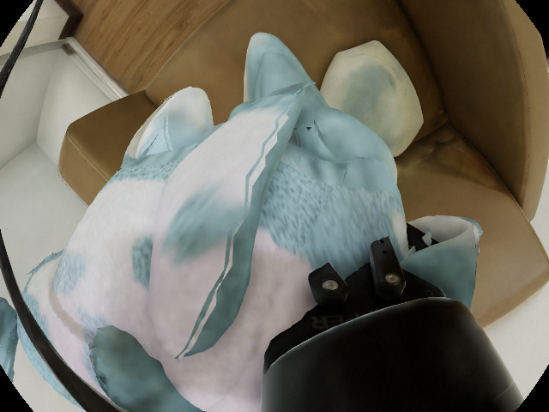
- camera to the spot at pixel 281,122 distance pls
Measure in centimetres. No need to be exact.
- 7 cm.
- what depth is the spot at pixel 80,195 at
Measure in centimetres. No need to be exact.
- 27 cm.
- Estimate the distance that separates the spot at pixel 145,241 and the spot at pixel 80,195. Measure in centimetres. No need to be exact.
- 35 cm.
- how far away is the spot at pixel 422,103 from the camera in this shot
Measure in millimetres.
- 374 mm.
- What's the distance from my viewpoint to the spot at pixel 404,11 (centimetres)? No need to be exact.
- 26 cm.
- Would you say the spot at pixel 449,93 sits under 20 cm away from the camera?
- Nope.
